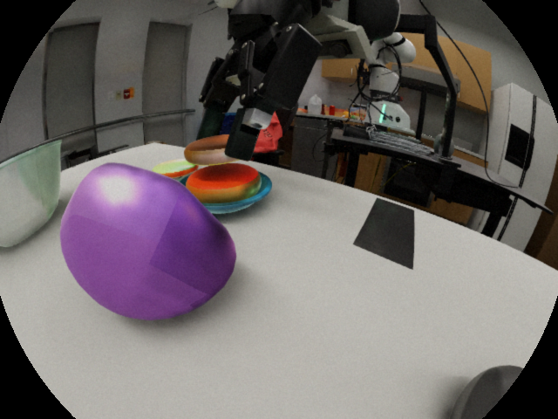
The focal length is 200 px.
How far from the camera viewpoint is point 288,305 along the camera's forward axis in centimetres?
8.8

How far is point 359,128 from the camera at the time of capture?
0.588 metres

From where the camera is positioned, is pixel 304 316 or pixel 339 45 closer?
pixel 304 316

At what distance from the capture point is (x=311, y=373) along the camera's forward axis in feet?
0.189

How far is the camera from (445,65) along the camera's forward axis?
0.237 m

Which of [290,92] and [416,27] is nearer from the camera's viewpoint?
[290,92]

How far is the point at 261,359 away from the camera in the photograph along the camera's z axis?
63 mm

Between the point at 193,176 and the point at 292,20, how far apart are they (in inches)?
6.45

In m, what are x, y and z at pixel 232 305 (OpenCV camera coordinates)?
(-0.022, 0.045, 0.085)

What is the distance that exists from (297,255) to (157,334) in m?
0.090

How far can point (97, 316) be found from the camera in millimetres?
61

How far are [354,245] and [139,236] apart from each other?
0.413 ft

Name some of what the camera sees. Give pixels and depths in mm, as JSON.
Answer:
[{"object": "orange-brown disc", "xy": [210, 148], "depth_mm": 140}, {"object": "purple toy", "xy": [124, 216], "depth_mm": 46}]

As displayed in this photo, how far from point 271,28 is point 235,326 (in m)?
0.197

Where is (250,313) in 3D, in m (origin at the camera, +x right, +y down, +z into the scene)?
(-0.013, 0.047, 0.082)

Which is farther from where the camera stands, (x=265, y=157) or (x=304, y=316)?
(x=265, y=157)

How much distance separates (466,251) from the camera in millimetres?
121

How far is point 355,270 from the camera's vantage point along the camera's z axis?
0.361ft
